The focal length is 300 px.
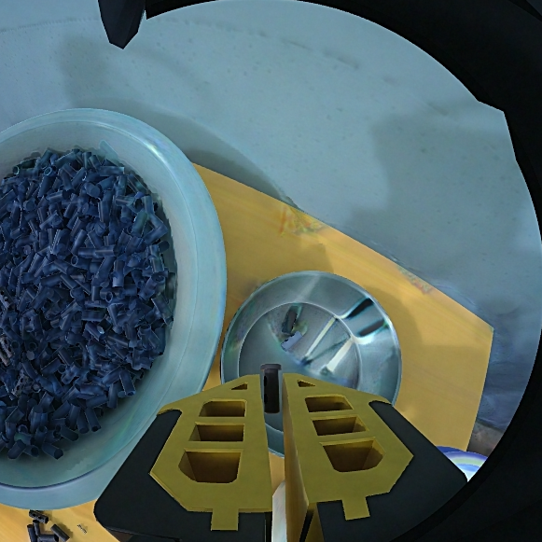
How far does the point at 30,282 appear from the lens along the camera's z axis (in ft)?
0.604

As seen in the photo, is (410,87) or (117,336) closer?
(410,87)

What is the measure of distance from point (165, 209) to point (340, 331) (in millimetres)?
177

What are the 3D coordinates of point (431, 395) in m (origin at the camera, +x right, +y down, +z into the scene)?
(0.164, 0.121, 0.256)

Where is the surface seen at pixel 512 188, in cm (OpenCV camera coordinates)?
(16.6, -6.2, 15.8)

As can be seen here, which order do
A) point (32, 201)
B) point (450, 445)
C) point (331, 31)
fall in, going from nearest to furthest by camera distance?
point (331, 31), point (32, 201), point (450, 445)

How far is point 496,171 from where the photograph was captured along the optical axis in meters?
0.155

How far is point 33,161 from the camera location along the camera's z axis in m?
0.188

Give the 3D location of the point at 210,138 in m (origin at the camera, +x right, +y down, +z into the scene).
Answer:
(-0.054, -0.122, 0.255)

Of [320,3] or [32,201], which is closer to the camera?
[320,3]

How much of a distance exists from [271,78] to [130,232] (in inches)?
5.60

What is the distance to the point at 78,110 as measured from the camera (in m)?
0.184

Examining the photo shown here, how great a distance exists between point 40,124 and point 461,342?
0.457 m

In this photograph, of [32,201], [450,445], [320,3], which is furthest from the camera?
[450,445]

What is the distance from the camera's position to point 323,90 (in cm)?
17.1

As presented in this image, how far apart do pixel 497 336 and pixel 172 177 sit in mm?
418

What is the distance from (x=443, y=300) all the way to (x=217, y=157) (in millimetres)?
280

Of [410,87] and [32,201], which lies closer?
[410,87]

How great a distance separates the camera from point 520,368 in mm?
358

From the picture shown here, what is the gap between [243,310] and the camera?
7.65 inches

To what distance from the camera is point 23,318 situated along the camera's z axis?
17.1 cm

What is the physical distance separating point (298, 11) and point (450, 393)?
1.151 ft

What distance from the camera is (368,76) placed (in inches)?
5.88
